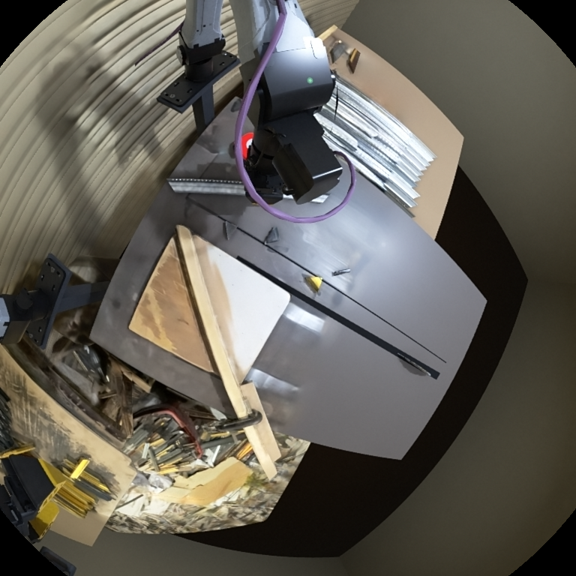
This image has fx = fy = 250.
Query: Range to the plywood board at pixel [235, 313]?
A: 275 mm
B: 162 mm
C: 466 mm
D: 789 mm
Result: C
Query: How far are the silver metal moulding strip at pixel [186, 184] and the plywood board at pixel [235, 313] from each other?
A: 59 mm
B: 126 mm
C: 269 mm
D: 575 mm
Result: C
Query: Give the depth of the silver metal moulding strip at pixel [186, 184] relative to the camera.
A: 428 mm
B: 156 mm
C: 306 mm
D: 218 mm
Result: A
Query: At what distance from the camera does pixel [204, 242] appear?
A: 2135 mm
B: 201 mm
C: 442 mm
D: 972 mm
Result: C
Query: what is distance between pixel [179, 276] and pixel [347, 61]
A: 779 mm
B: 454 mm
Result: A
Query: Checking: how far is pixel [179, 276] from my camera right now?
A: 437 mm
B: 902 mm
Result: A
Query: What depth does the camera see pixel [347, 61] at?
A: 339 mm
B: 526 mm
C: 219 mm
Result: B
